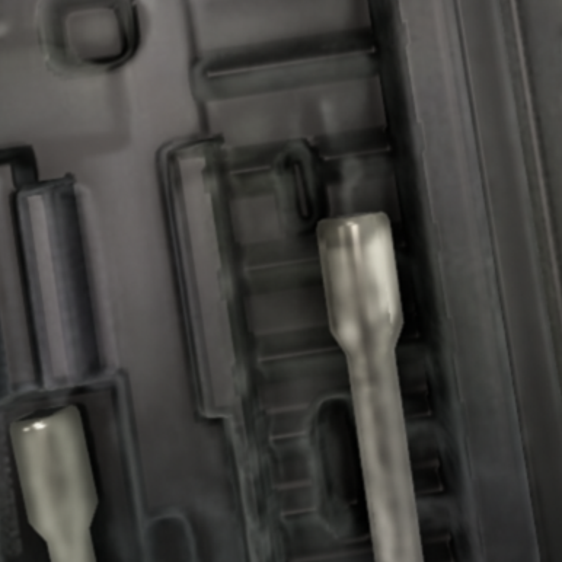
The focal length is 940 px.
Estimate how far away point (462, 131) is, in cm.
14.2
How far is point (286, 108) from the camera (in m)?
0.15
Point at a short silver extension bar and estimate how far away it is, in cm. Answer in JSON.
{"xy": [66, 504], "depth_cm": 14.8}
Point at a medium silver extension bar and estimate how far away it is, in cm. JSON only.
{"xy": [373, 267], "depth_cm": 13.8}
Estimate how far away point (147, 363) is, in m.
0.15
